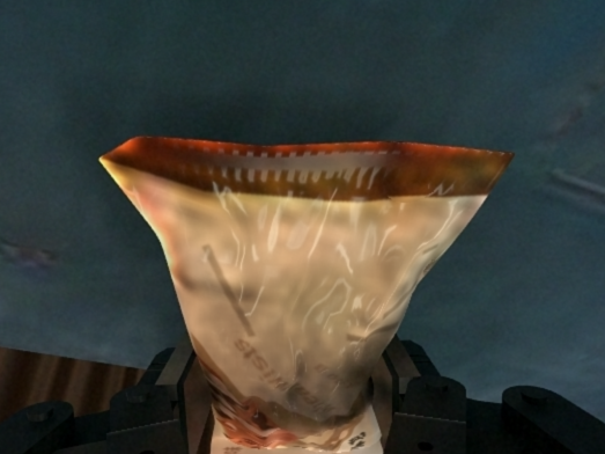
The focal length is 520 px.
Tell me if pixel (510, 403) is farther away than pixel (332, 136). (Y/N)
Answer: N
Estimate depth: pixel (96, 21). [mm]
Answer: 106 millimeters
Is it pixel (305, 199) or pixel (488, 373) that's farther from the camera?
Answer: Pixel (488, 373)
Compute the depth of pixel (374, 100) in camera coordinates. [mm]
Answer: 123 millimeters
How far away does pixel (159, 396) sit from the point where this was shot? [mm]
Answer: 110 millimeters
